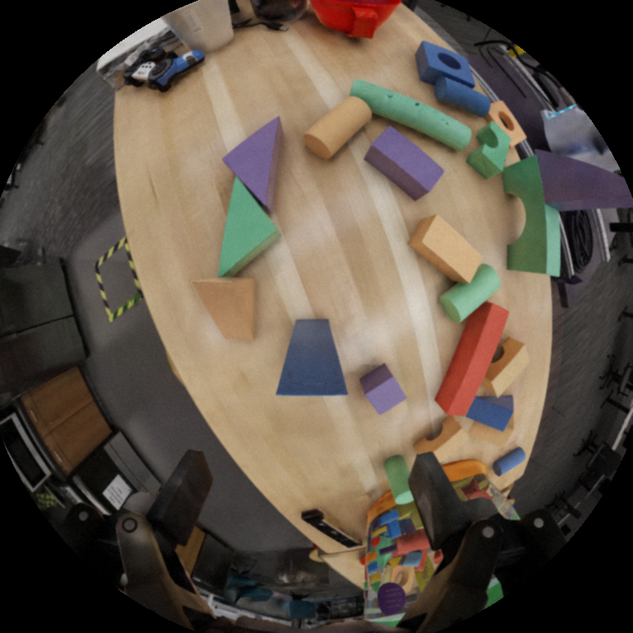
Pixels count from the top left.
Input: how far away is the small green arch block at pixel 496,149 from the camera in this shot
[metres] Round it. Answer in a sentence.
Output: The z-distance from the camera to the small green arch block at pixel 496,149 is 0.17 m.
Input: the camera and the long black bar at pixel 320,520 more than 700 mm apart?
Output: no
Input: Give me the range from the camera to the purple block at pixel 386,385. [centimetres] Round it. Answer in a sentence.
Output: The distance between the lens and the purple block at pixel 386,385 is 23 cm.
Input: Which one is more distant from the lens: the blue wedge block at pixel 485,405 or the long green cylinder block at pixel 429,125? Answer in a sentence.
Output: Of the blue wedge block at pixel 485,405 and the long green cylinder block at pixel 429,125, the one farther from the camera is the blue wedge block.
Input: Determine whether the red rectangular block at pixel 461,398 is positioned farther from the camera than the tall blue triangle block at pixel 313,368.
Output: yes
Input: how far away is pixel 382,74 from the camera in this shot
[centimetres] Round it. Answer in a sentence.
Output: The depth of pixel 382,74 is 18 cm.
